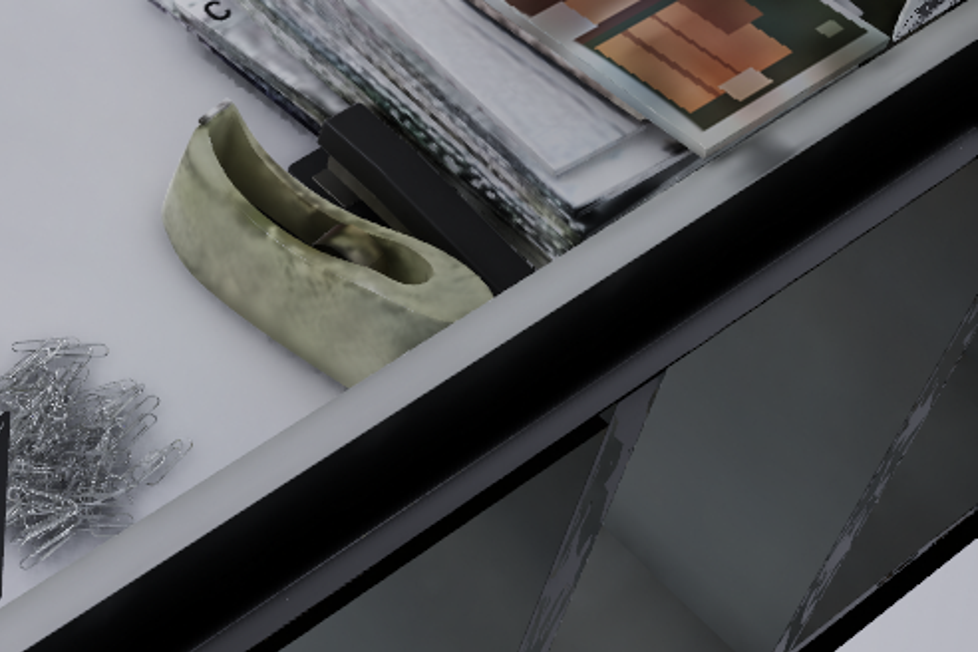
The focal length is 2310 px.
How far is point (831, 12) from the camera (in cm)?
115.8
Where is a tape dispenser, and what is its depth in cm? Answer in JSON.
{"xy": [346, 319], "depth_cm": 108.9}
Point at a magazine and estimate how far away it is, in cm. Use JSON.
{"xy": [635, 167], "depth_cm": 110.6}
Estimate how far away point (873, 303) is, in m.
1.61
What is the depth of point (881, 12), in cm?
123.6
